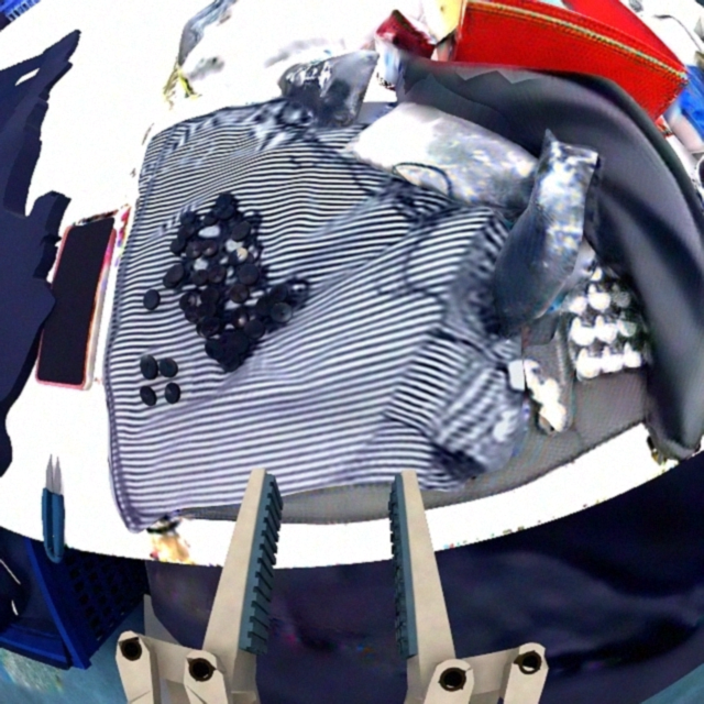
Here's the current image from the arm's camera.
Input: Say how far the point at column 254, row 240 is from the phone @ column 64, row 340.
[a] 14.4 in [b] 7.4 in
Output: b
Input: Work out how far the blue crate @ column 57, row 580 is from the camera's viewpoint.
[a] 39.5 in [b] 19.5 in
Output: b
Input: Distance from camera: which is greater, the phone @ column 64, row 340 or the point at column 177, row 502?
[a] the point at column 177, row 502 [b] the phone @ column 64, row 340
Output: b
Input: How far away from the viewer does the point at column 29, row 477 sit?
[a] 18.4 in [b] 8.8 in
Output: b
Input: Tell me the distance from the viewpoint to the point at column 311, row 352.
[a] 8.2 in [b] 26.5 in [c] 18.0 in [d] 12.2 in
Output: a
